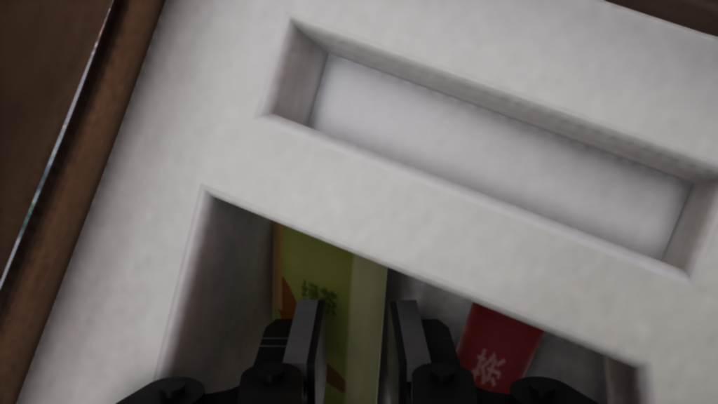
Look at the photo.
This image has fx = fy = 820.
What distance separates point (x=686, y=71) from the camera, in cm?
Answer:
14.6 centimeters
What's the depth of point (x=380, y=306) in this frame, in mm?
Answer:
205 millimeters
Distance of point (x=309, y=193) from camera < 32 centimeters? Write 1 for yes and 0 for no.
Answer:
1
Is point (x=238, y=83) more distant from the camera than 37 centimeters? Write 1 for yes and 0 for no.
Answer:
0
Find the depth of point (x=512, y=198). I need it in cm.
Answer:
18.1 centimeters
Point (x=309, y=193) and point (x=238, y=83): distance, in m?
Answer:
0.026 meters
